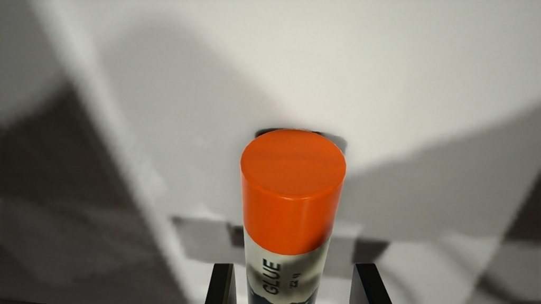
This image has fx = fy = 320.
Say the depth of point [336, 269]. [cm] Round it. 13 cm.
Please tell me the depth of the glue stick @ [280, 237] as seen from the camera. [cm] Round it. 8 cm.
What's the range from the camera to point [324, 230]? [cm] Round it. 8 cm.
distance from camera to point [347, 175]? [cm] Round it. 10 cm.
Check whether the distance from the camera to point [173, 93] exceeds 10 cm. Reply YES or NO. NO.
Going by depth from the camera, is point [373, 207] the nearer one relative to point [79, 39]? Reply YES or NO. NO.
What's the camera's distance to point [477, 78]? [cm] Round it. 7 cm.
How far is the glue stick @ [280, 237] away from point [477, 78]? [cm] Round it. 6 cm.
